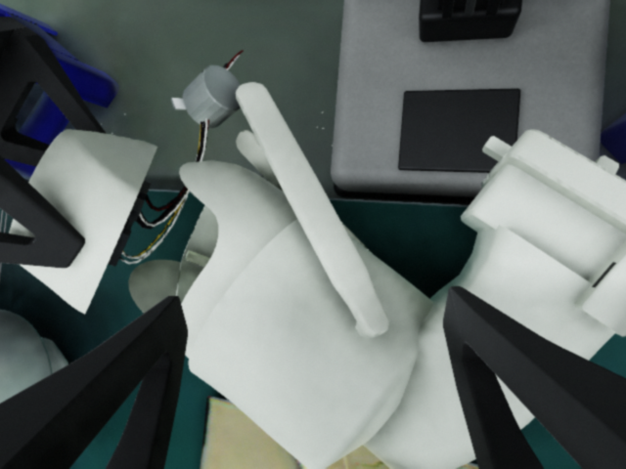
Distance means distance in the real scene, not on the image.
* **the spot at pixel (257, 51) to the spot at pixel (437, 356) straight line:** 109.5 centimeters
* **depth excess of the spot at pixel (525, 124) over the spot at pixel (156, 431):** 66.7 centimeters
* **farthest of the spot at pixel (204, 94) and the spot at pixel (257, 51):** The spot at pixel (257, 51)
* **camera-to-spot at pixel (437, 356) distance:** 16.0 centimeters
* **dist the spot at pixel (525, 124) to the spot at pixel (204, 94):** 71.5 centimeters
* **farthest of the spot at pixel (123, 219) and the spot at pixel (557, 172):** The spot at pixel (123, 219)
